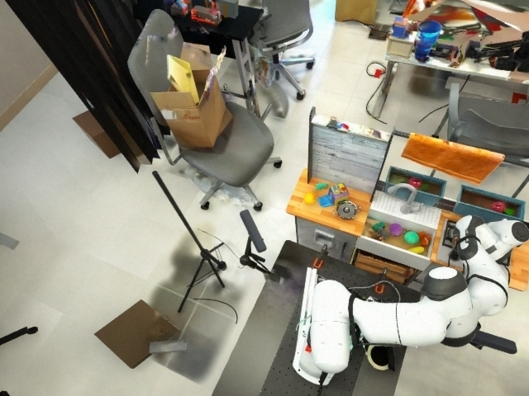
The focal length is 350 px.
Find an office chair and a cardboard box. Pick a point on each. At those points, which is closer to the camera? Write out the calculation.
Office chair: at (285, 15), depth: about 240.4 cm
Cardboard box: at (194, 112), depth: about 192.3 cm
Compare the depths: 192.3 < 240.4
Answer: cardboard box
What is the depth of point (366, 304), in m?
0.963
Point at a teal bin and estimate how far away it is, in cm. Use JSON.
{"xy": [463, 211], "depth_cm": 160.6}
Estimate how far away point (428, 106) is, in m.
2.781
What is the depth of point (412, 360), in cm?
191.1
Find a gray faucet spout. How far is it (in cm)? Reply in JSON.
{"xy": [394, 187], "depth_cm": 160.6}
